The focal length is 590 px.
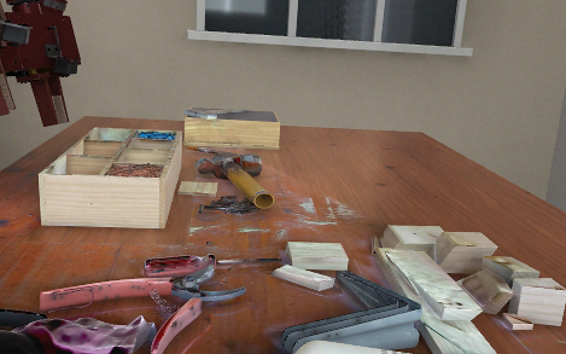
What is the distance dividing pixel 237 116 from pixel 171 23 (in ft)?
5.398

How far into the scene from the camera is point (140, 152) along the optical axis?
834mm

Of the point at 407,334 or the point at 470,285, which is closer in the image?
the point at 407,334

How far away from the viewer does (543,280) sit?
528 millimetres

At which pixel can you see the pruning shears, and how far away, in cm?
(169, 286), 52.6 cm

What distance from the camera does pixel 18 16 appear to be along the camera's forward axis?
77.3 centimetres

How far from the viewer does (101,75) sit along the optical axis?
2.690 meters

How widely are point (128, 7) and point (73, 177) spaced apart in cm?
215.8

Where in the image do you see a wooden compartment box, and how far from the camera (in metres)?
[126, 197], 0.684 metres

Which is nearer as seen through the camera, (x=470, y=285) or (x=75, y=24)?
(x=470, y=285)

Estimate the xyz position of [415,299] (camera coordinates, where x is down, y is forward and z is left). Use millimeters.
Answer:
(110, 528, -120)

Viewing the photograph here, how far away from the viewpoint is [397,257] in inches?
23.19

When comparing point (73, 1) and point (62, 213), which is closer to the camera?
point (62, 213)

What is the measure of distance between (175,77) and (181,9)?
1.033 ft

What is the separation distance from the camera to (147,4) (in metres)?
2.653

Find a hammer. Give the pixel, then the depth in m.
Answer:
(234, 169), 0.891 m

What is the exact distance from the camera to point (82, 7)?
2.601 meters

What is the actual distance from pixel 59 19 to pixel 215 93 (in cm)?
196.5

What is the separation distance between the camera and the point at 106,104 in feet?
8.949

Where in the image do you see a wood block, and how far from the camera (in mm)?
(534,302), 516 mm

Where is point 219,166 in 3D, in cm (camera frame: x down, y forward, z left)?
(-1.7, 92.6, 10.1)
